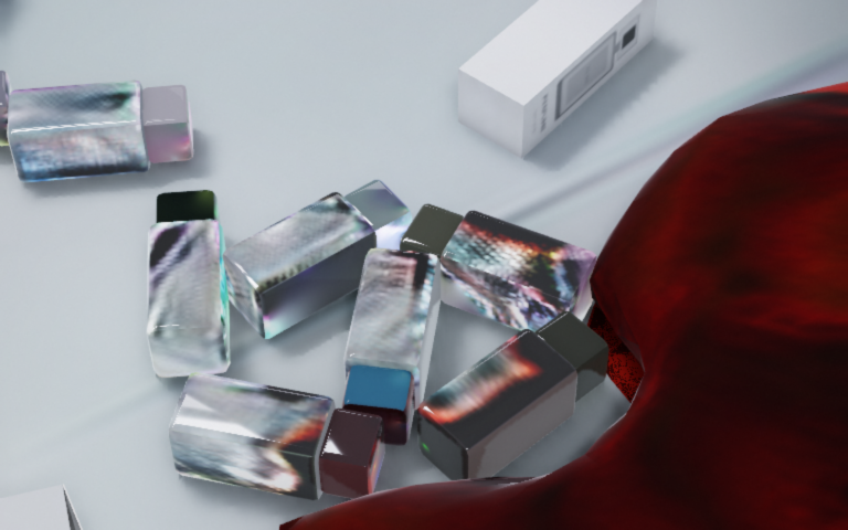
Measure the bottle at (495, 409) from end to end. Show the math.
Physical size ≈ 10.1 cm
Edges: (428, 460), (597, 334)
Size in the image = √((597 − 428)² + (460 − 334)²) = 211 px
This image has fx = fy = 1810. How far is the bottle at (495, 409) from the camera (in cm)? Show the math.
Distance from the camera = focal length × physical size / size in the image = 1810 × 10.1 / 211 = 86.6 cm
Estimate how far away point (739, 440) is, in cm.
78.5
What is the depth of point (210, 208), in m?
0.93
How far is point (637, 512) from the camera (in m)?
0.77
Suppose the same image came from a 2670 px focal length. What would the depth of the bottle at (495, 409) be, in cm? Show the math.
Distance from the camera = focal length × physical size / size in the image = 2670 × 10.1 / 211 = 127.8 cm
